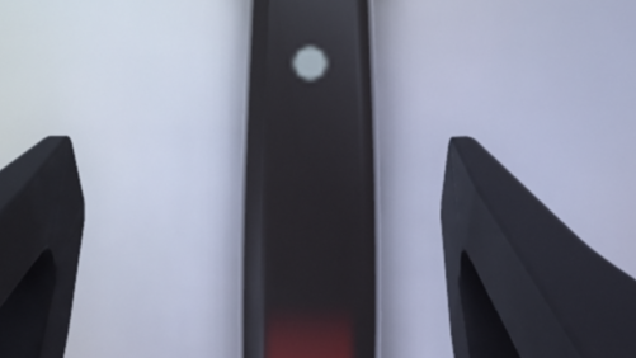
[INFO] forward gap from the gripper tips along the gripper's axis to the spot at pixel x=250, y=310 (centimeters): 1.4
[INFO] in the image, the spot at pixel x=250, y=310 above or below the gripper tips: below
